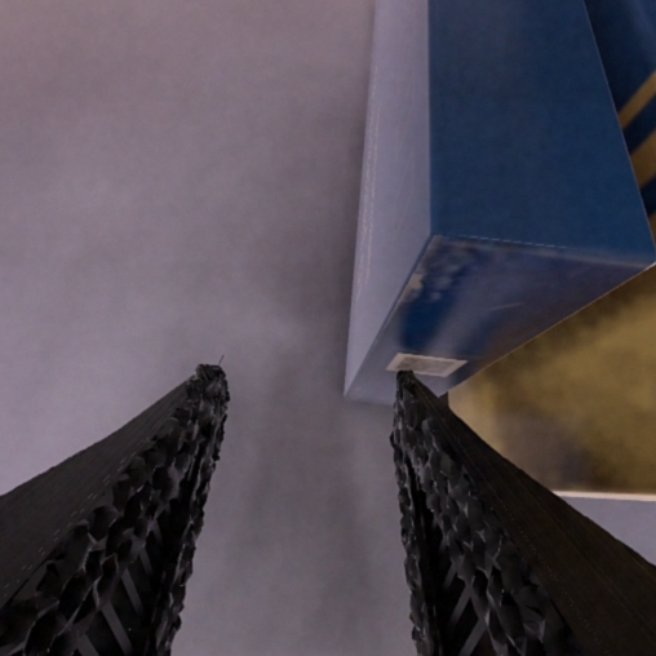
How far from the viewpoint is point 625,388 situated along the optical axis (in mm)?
63

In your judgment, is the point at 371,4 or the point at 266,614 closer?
the point at 266,614

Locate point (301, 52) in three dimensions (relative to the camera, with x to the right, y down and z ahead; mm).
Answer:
(-14, -147, 200)

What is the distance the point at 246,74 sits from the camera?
192 mm

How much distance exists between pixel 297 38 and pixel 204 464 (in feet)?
0.720

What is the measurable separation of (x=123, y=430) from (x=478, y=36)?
3.26 inches

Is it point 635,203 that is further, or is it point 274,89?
point 274,89

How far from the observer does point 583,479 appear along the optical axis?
0.072m

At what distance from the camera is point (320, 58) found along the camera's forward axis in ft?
0.654

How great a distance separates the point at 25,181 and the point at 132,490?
0.169 meters

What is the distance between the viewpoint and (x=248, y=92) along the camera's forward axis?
18.8 cm

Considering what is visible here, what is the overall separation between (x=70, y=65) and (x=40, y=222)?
0.312 ft

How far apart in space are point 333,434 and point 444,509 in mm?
73

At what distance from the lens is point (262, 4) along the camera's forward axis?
0.698 ft

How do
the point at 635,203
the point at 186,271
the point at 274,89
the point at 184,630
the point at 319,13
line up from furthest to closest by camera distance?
the point at 319,13 → the point at 274,89 → the point at 186,271 → the point at 184,630 → the point at 635,203

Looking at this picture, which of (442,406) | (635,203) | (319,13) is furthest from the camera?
(319,13)

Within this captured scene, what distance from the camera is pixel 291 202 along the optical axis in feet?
0.545

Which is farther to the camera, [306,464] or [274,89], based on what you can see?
[274,89]

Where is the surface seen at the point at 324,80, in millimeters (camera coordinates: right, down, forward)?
(-2, -126, 194)

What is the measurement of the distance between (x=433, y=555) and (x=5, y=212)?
191 mm

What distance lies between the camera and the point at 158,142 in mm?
173

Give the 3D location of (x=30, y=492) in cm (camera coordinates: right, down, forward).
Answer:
(-3.6, 2.0, 5.0)

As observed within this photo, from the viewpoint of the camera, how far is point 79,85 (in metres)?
0.182
